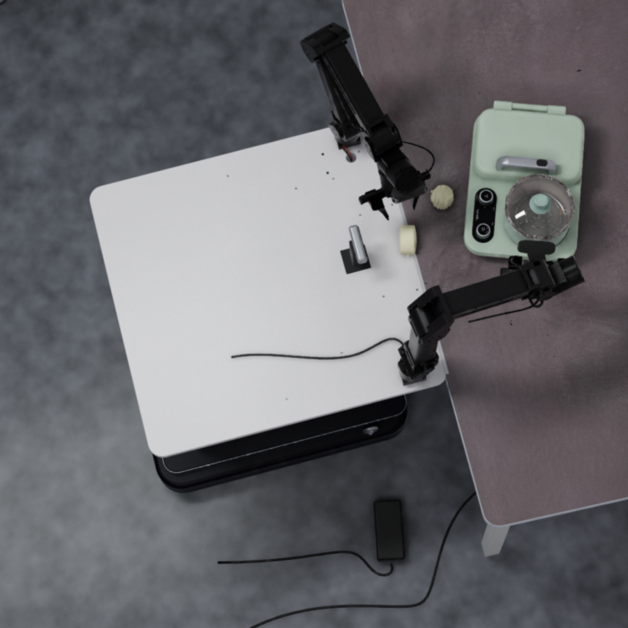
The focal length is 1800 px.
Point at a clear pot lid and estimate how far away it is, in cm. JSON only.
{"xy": [532, 205], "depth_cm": 408.3}
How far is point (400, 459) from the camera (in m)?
4.870
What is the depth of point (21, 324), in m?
5.019
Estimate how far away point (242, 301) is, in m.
4.219
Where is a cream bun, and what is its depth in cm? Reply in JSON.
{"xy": [438, 195], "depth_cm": 424.4}
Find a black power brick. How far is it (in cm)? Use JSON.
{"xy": [386, 544], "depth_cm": 477.0}
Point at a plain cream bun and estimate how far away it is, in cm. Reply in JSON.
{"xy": [406, 240], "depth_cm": 420.5}
